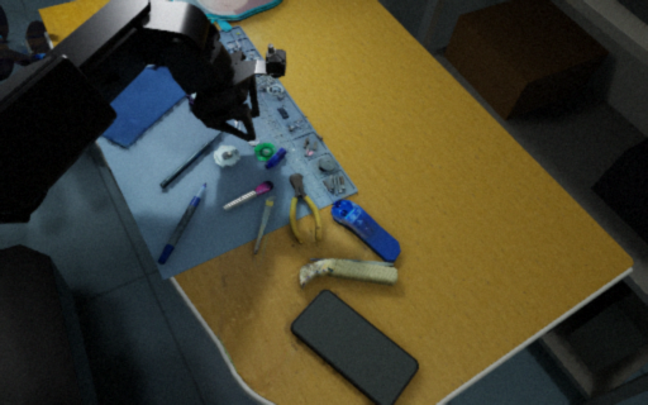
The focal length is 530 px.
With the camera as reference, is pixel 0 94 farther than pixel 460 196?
No

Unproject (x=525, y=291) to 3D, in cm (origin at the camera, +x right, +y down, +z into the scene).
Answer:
(28.9, 12.8, 76.1)

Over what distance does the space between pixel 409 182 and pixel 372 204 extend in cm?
7.7

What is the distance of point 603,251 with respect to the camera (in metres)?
0.818

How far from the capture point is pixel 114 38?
0.595 m

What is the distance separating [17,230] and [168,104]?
3.531ft

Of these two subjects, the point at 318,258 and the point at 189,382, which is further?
the point at 189,382

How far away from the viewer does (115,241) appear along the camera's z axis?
5.479ft

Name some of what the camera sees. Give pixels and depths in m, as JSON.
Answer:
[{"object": "cream bar", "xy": [385, 279], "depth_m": 0.727}, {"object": "yellow handled cutting pliers", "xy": [301, 194], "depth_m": 0.793}, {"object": "white watch movement holder", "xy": [225, 158], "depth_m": 0.818}, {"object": "black phone", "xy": [380, 379], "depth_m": 0.656}, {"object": "grey repair mat", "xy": [162, 220], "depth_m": 0.751}, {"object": "blue marker pen", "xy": [193, 206], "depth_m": 0.755}]

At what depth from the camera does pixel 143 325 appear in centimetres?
153.2

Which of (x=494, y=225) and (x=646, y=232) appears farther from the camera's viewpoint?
(x=646, y=232)

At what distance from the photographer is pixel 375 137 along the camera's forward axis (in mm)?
891

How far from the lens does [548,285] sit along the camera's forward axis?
2.532 ft

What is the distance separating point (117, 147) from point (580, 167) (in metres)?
1.118

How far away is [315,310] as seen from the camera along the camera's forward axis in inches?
27.37

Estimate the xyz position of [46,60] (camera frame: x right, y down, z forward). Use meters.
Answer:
(-0.278, -0.143, 0.533)

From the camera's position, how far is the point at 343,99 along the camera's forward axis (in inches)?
36.65

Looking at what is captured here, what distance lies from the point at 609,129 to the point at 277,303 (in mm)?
1177
